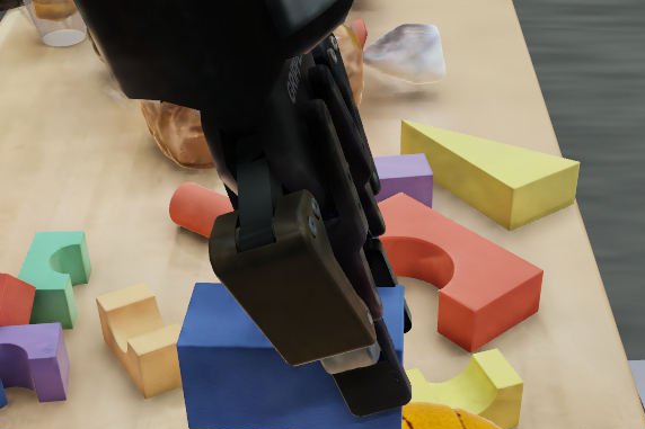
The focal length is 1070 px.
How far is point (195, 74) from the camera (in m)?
0.269
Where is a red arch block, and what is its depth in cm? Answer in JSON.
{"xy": [421, 246], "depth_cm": 80.4}
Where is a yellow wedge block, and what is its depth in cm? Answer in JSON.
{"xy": [470, 163], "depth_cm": 88.6}
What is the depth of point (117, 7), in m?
0.263
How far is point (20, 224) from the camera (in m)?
0.886
